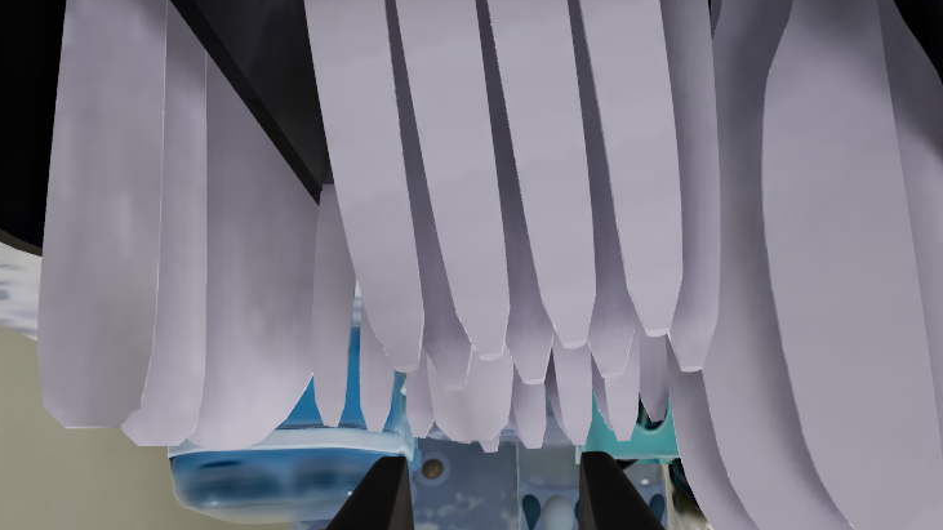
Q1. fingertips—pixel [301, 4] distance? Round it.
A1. 6 cm

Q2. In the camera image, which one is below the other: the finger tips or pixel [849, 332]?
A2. the finger tips

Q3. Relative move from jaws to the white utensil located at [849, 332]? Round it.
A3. right by 5 cm, up by 0 cm, forward by 3 cm

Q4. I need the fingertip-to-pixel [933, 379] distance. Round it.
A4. 6 cm

